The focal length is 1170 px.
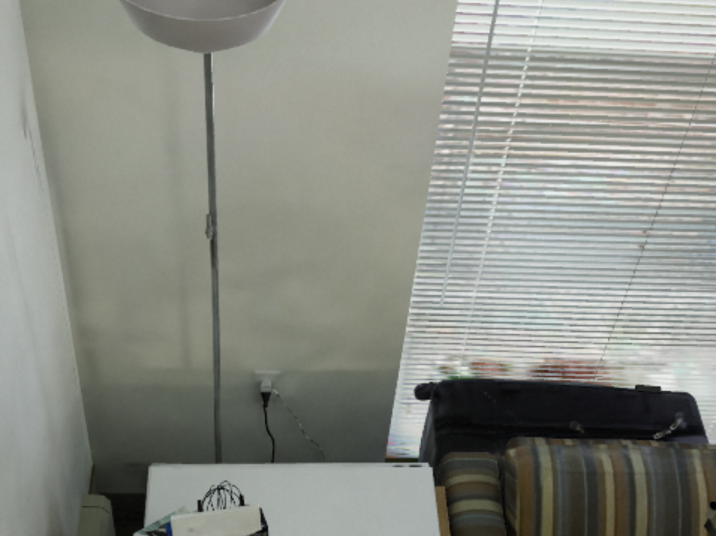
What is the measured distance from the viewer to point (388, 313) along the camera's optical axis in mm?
2740

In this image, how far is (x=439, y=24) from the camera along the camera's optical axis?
86.25 inches

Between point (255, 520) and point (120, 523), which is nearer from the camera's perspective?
point (255, 520)

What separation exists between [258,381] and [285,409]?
0.432 ft

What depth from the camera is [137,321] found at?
8.924ft

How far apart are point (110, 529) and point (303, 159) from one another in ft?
3.826

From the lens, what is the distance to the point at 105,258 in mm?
2575

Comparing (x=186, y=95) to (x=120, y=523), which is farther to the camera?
(x=120, y=523)

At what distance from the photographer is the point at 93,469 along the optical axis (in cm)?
309.5

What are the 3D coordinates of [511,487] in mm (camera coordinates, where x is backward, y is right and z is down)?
(-2476, 327, 467)

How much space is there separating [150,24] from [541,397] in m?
1.613

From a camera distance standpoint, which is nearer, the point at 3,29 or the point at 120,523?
the point at 3,29

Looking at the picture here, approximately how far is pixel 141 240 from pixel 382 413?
82.7cm

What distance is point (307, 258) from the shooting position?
260.1 centimetres

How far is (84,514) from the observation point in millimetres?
2902

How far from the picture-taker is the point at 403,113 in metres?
2.331

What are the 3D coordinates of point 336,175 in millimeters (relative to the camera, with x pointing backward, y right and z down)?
(-2438, -45, -190)

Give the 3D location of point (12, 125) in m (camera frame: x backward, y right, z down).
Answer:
(-2.074, -0.601, -0.248)

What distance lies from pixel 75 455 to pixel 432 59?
1309 millimetres

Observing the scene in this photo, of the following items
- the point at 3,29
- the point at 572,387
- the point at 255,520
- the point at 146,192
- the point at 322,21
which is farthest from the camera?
the point at 572,387

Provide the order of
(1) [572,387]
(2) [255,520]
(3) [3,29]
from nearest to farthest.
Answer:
(2) [255,520]
(3) [3,29]
(1) [572,387]

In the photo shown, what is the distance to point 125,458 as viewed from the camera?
3.096 meters

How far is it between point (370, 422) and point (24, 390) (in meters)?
1.075
